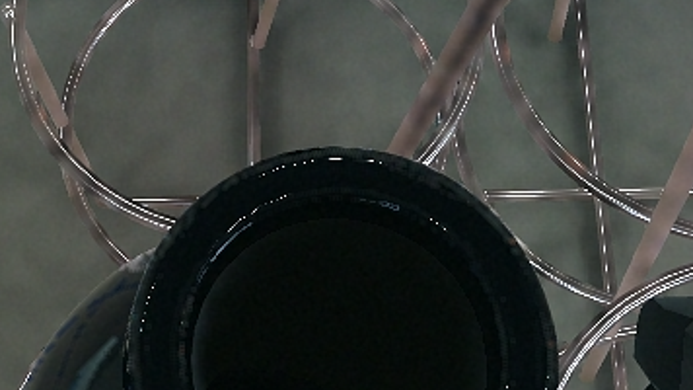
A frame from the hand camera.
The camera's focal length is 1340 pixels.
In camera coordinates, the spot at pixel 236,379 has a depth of 292 millimeters.
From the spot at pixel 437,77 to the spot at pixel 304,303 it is 50 millimeters.
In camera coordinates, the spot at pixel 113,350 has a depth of 154 millimeters.
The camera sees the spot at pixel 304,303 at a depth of 116 millimeters.
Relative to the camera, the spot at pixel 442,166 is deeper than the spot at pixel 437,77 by 136 millimeters.
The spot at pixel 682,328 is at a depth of 107 millimeters.
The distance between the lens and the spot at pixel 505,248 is 86 millimeters.
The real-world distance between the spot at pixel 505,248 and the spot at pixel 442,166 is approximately 210 millimeters.
